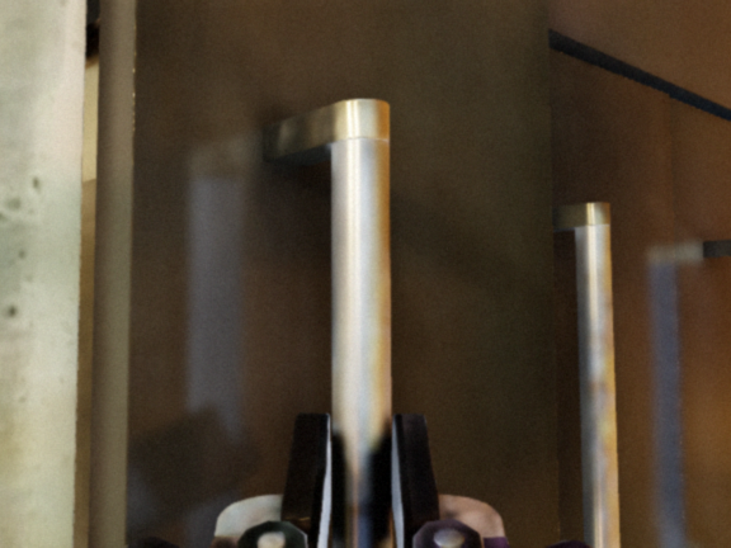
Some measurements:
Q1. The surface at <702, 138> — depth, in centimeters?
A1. Close to 44.9 cm.

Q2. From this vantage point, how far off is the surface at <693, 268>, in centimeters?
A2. 43.3 cm or so.

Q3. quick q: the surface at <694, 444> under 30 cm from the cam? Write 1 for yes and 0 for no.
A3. 0

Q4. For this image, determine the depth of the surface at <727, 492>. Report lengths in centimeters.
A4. Close to 44.3 cm.

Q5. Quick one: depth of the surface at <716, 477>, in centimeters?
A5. Looks like 43.5 cm.

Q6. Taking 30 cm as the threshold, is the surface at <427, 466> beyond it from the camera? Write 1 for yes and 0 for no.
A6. 0

